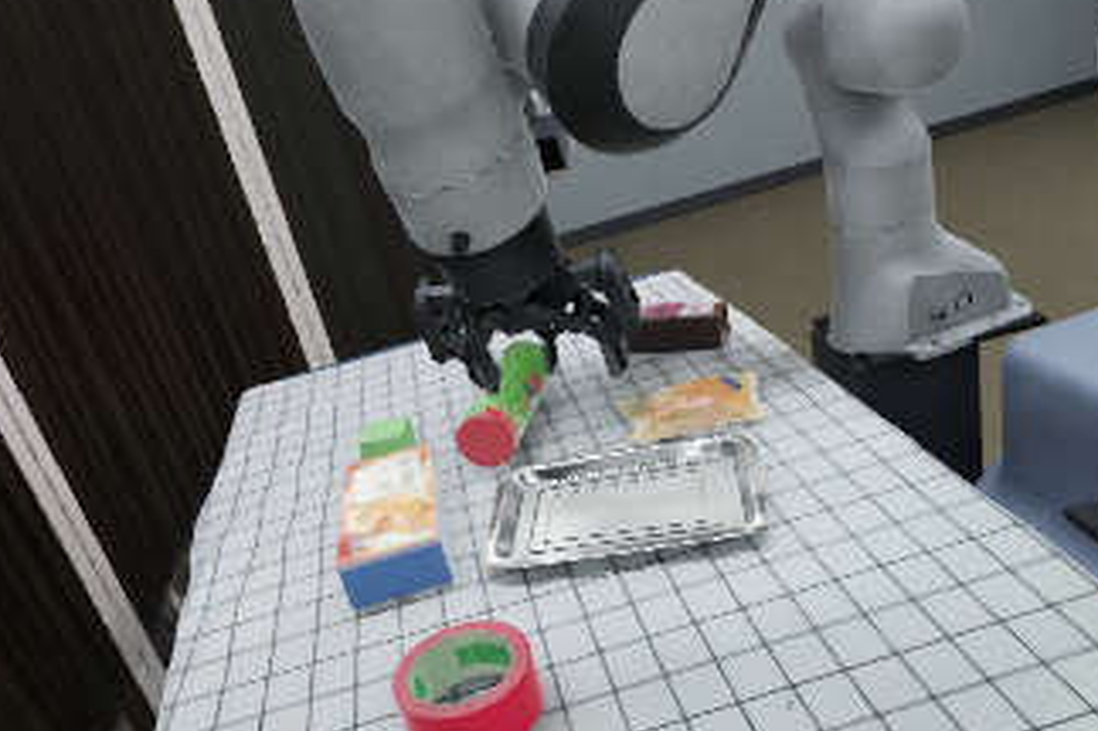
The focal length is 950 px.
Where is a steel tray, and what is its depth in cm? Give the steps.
Pixel: (552, 518)
Opposite edges: (489, 521), (761, 479)
Size in the image = sqrt((761 - 489)^2 + (521 - 479)^2) = 275 px
True size: about 25.5 cm
Distance = focal length * true size / size in the image = 950 * 25.5 / 275 = 88.1 cm
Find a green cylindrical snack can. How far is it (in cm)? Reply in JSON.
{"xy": [491, 416], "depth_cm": 100.9}
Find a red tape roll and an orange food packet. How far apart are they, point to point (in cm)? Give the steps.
Red tape roll: pixel (477, 647), depth: about 72.1 cm
Orange food packet: pixel (705, 406), depth: about 100.6 cm
Gap across the image: about 29.1 cm
Depth gap = 100.6 - 72.1 = 28.5 cm
Total distance = sqrt(gap across the image^2 + depth gap^2) = sqrt(29.1^2 + 28.5^2) = 40.7 cm
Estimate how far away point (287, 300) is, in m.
1.801
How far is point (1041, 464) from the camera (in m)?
0.968
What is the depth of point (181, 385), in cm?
159.8
